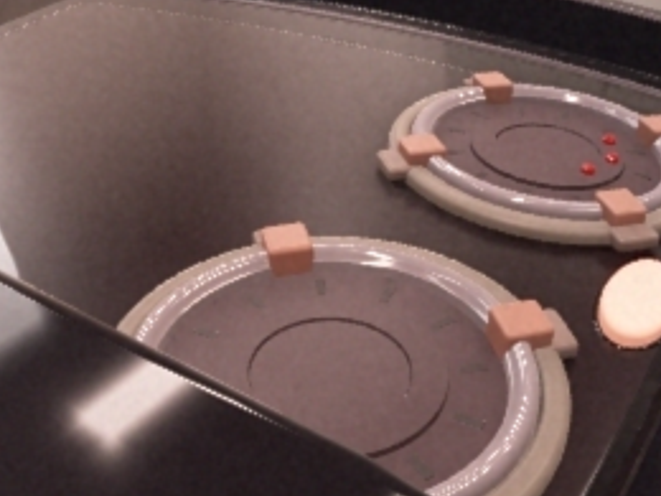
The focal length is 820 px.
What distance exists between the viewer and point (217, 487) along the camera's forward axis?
0.081m

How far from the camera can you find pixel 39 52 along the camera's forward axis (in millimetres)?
309

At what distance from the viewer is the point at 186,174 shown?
0.710 ft

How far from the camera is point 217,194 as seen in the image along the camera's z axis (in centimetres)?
20.7

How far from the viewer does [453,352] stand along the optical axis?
0.505 ft

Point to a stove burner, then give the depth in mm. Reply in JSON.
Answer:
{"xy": [621, 194], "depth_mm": 191}

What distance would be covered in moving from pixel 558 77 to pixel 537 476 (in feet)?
0.610

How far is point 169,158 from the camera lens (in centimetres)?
22.4

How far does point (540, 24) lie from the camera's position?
0.377 metres

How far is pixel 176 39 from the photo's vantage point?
0.310m

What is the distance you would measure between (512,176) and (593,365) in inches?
2.69

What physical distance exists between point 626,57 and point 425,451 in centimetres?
28.4

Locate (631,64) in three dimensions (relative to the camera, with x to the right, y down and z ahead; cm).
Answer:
(14.0, -8.5, 35.9)

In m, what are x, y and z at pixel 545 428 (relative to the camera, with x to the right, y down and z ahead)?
(0.037, 0.029, 0.134)
